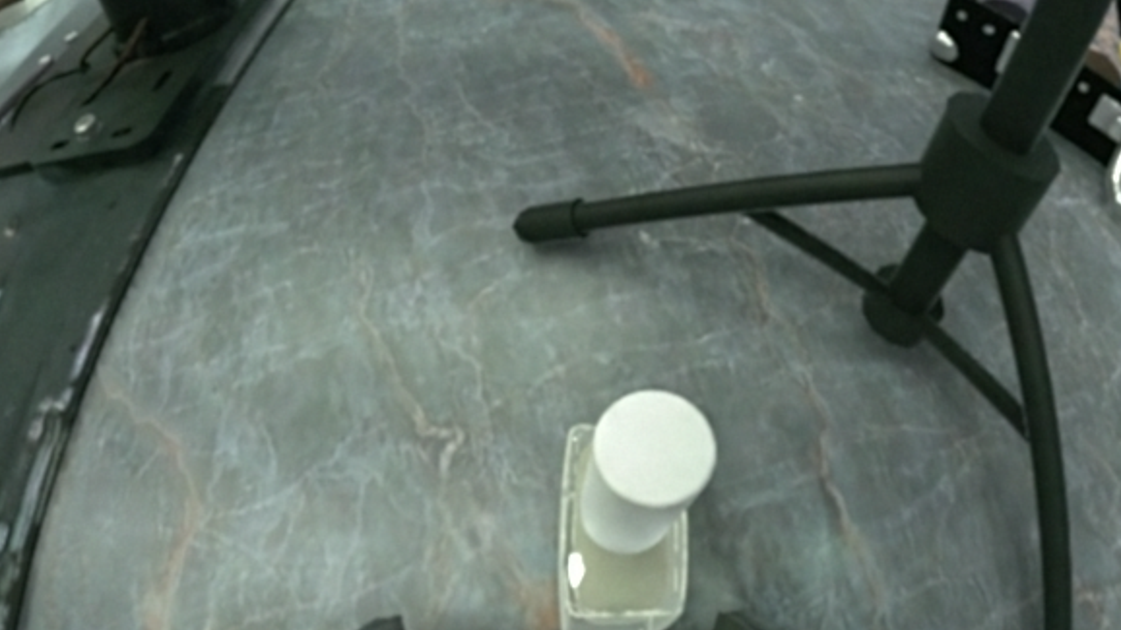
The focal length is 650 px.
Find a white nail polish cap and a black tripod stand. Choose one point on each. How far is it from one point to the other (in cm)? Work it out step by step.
White nail polish cap: at (648, 446), depth ≈ 7.8 cm
Black tripod stand: at (976, 171), depth ≈ 9.8 cm
Difference across the image ≈ 8.5 cm
Depth difference = 9.8 − 7.8 = 2.0 cm
Distance = √(difference across the image² + depth difference²) = √(8.5² + 2.0²) = 8.7 cm
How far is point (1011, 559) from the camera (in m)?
0.128
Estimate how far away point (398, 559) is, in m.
0.137
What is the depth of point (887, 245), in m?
0.180
